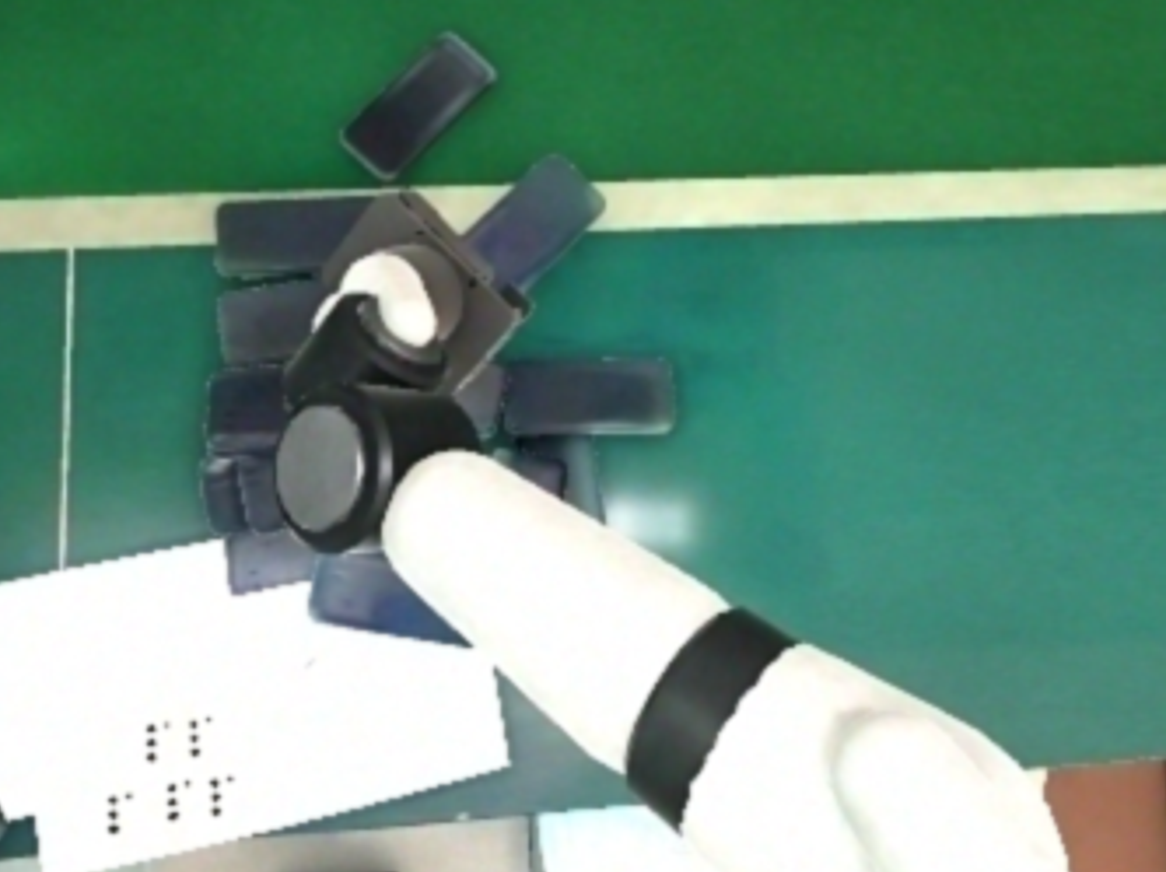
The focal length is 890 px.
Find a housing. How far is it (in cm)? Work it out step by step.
Pixel: (442, 78)
Opposite edges: (364, 160), (472, 52)
Apparent span = sqrt((472 - 364)^2 + (160 - 52)^2) = 153 px
Real span: about 11.6 cm
Distance = focal length * real span / apparent span = 890 * 11.6 / 153 = 67.5 cm
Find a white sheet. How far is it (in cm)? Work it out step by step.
Pixel: (302, 705)
Opposite edges: (228, 599), (279, 826)
Apparent span = sqrt((279 - 228)^2 + (826 - 599)^2) = 233 px
Real span: about 14.6 cm
Distance = focal length * real span / apparent span = 890 * 14.6 / 233 = 55.8 cm
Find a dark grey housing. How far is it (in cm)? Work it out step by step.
Pixel: (597, 400)
Opposite edges: (504, 395), (671, 395)
Apparent span = 671 - 504 = 167 px
Real span: about 11.7 cm
Distance = focal length * real span / apparent span = 890 * 11.7 / 167 = 62.4 cm
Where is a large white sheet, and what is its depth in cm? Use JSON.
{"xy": [141, 593], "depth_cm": 58.2}
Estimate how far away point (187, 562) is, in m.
0.59
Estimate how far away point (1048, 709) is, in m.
0.62
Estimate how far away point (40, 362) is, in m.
0.60
